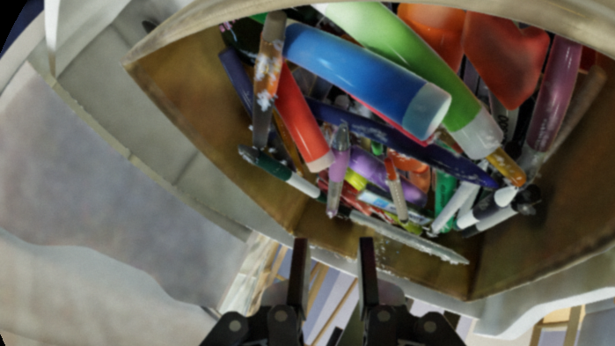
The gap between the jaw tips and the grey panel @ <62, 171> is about twenty centimetres.
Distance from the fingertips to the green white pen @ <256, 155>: eight centimetres.
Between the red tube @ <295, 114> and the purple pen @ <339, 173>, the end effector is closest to the purple pen.
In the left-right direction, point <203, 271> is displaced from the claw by fifteen centimetres to the left.
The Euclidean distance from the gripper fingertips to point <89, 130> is nineteen centimetres.
